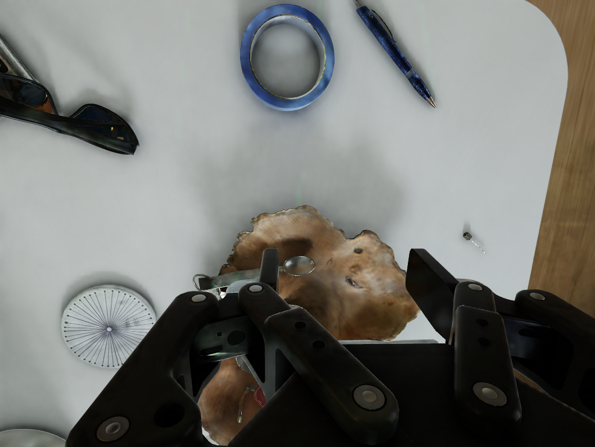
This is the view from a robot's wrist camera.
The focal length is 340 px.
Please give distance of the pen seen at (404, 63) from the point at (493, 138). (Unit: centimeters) Close to 14.3 centimeters.
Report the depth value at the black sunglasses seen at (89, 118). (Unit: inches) The depth is 13.7 inches.
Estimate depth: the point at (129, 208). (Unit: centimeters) Roughly 37.4 centimeters from the viewpoint.
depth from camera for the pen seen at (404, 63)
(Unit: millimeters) The camera is 363 millimeters from the pen seen at (404, 63).
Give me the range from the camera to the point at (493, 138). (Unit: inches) The camera is 15.9 inches from the point at (493, 138).
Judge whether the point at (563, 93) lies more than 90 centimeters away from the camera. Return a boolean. false
